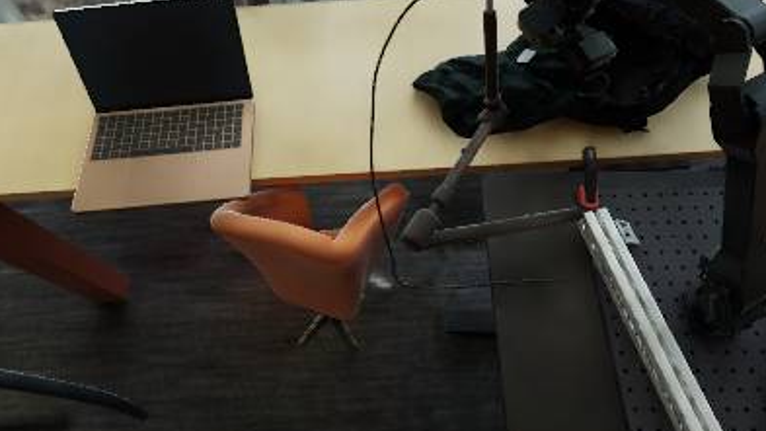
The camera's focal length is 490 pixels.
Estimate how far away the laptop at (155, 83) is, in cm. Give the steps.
True span ~ 37.2 cm
Edges: (147, 0), (168, 206)
Span in the image = sqrt((168 - 147)**2 + (206 - 0)**2) = 207 px
Distance from the camera = focal length * true span / span in the image = 490 * 37.2 / 207 = 88.1 cm
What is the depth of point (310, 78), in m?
1.03
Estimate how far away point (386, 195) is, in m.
0.93
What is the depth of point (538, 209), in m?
0.85
